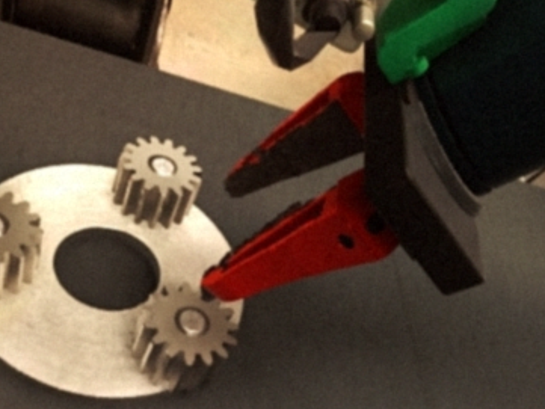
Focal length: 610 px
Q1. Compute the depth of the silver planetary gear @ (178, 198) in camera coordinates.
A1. The silver planetary gear @ (178, 198) sits 11.9 inches from the camera.

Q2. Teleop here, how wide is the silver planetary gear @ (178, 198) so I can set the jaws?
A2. A grasp on the silver planetary gear @ (178, 198) requires a jaw opening of about 1.7 inches.

